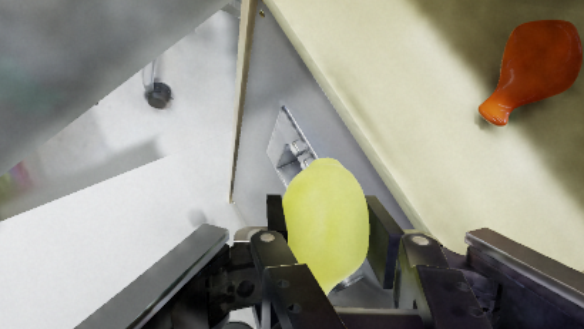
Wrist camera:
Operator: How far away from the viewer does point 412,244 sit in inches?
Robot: 5.0 inches
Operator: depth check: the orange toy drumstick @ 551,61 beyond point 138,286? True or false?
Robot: true
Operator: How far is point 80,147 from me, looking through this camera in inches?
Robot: 36.2 inches
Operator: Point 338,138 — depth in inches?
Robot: 10.8 inches
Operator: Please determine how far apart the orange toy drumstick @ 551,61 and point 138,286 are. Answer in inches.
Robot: 9.9 inches
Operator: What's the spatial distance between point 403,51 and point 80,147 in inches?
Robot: 35.9 inches
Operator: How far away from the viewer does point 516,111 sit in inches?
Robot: 10.0 inches
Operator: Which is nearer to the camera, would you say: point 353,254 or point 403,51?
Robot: point 353,254
